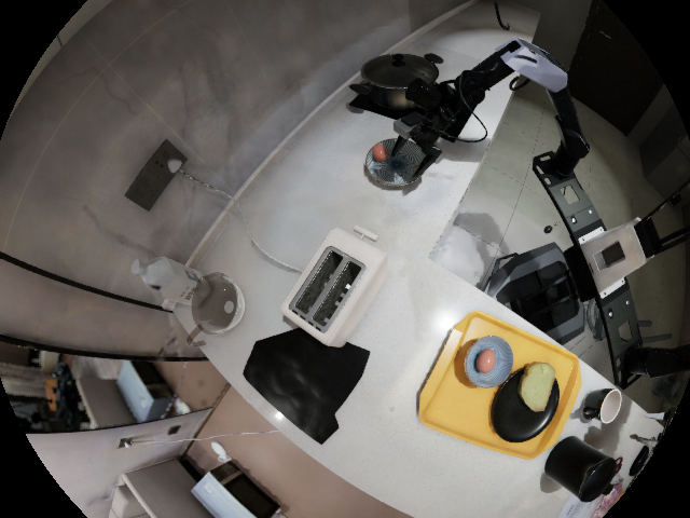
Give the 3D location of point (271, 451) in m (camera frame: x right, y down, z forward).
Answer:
(-0.478, 1.246, 1.245)

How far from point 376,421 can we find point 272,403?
10.63 inches

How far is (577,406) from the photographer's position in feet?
1.27

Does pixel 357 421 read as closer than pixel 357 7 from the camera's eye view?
Yes

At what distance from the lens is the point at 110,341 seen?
0.54 meters

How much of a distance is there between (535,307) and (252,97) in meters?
1.49

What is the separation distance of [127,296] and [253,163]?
0.58m

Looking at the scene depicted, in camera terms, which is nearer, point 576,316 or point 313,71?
point 313,71

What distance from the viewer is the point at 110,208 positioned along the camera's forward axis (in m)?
0.40

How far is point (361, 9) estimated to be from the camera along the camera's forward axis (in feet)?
2.02

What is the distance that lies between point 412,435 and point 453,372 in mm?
180

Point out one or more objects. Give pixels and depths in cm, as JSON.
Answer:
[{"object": "black kettle", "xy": [563, 441], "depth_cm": 35.2}, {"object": "cookware", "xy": [391, 76], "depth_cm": 67.0}, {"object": "cooking pot", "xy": [385, 98], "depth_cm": 73.8}, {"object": "toaster", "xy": [343, 261], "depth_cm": 47.4}, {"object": "plastic bottle", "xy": [179, 275], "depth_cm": 57.0}, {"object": "black plate", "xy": [516, 418], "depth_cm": 42.3}]

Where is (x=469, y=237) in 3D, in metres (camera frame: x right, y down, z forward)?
(0.777, -0.131, 1.434)

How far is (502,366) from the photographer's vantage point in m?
0.46

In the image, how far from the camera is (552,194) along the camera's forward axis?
578mm

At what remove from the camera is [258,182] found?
77.9 cm

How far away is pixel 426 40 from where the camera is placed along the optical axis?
3.111ft
